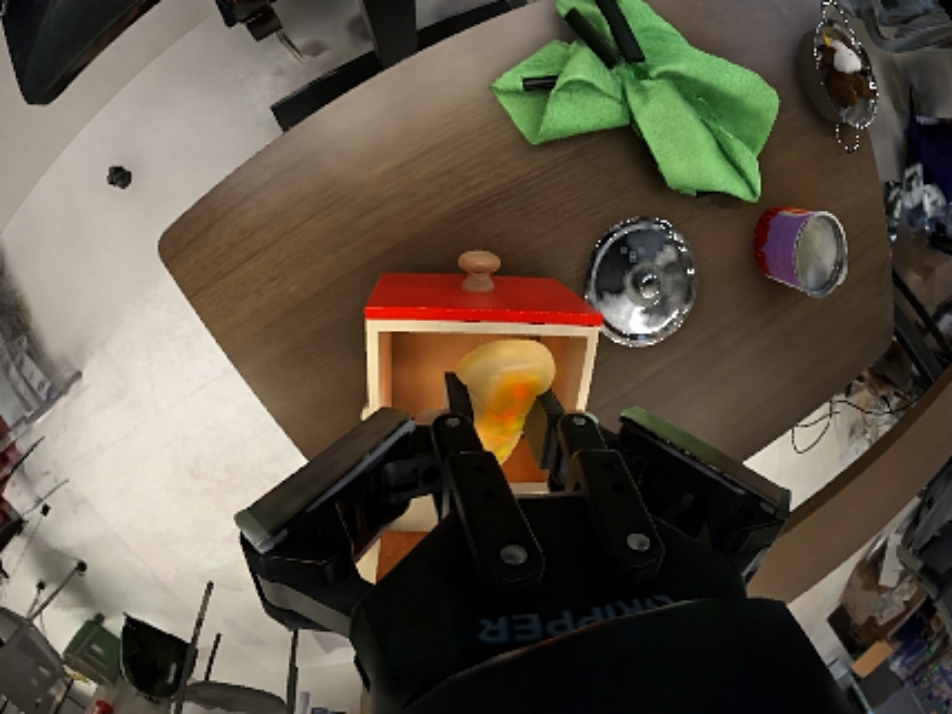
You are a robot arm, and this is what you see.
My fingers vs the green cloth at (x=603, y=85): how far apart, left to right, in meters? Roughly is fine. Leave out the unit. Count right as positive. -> +0.08
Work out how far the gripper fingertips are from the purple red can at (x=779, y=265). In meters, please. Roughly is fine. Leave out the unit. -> 0.27
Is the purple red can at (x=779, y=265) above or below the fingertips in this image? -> above
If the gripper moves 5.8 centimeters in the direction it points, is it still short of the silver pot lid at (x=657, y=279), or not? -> yes
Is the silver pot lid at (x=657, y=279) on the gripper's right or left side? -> right
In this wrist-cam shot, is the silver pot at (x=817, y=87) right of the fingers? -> yes
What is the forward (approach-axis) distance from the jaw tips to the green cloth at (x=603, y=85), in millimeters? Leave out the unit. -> 106
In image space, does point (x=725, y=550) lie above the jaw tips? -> no
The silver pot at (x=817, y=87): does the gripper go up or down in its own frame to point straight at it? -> up
